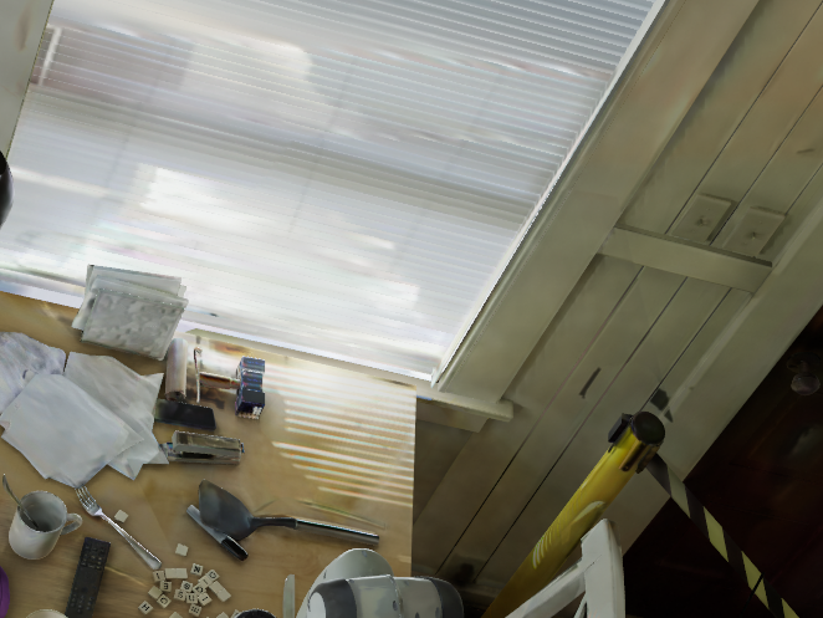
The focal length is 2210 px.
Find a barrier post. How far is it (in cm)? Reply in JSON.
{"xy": [619, 460], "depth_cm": 396.7}
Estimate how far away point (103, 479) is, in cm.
383.8
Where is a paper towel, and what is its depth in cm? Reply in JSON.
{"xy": [85, 437], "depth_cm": 384.2}
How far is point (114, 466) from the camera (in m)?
3.85
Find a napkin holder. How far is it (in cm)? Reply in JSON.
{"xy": [153, 311], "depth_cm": 392.3}
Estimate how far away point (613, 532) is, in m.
3.90
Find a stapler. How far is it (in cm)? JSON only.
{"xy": [179, 445], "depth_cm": 386.8}
